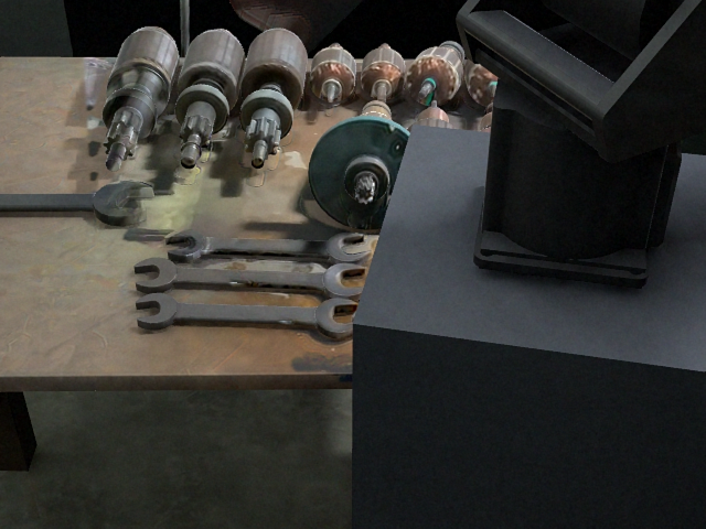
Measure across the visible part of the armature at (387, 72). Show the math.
Real size ≈ 3.5 cm
Edge pixels: (360, 72), (404, 72)
Size in the image = 404 - 360 = 44 px
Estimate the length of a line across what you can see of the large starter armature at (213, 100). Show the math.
Real size ≈ 4.5 cm
Edge pixels: (177, 92), (234, 105)
Size in the image = sqrt((234 - 177)^2 + (105 - 92)^2) = 58 px
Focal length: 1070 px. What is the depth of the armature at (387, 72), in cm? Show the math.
Distance = focal length * real size / size in the image = 1070 * 3.5 / 44 = 85.1 cm
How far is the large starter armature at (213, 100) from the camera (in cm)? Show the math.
Distance = focal length * real size / size in the image = 1070 * 4.5 / 58 = 83.0 cm
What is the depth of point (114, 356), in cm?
64.2
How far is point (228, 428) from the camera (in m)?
1.135
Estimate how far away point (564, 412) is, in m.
0.390
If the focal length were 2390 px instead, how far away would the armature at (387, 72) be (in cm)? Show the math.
Distance = focal length * real size / size in the image = 2390 * 3.5 / 44 = 190.1 cm
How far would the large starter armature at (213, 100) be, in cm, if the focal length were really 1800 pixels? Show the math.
Distance = focal length * real size / size in the image = 1800 * 4.5 / 58 = 139.7 cm
